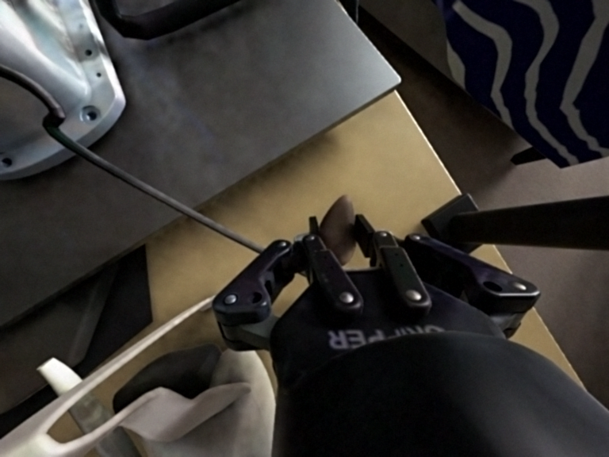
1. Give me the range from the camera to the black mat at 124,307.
0.208 m
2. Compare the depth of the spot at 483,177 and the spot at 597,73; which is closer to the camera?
the spot at 597,73
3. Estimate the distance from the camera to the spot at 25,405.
0.201 m
